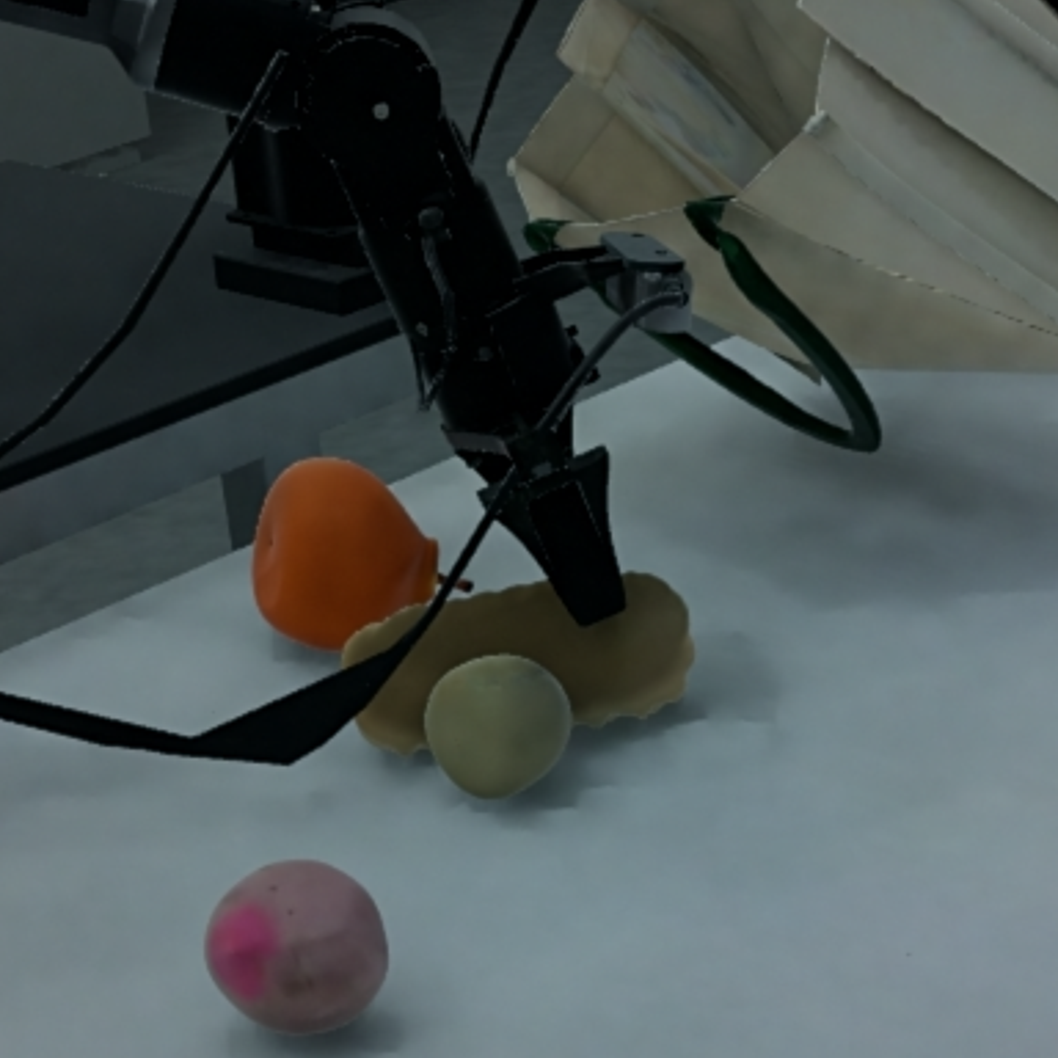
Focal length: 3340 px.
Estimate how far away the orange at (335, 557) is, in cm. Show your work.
Actual span: about 8.2 cm
Endpoints: (270, 623), (396, 497)
Span in the image = sqrt((396 - 270)^2 + (623 - 497)^2) = 178 px
Distance from the camera = focal length * actual span / span in the image = 3340 * 8.2 / 178 = 153.9 cm
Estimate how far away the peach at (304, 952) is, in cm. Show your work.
Actual span: about 6.4 cm
Endpoints: (236, 884), (363, 1011)
Span in the image = sqrt((363 - 236)^2 + (1011 - 884)^2) = 180 px
Distance from the camera = focal length * actual span / span in the image = 3340 * 6.4 / 180 = 118.8 cm
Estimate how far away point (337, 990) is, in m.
1.183
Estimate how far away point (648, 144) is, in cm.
169.2
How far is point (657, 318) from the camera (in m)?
1.375
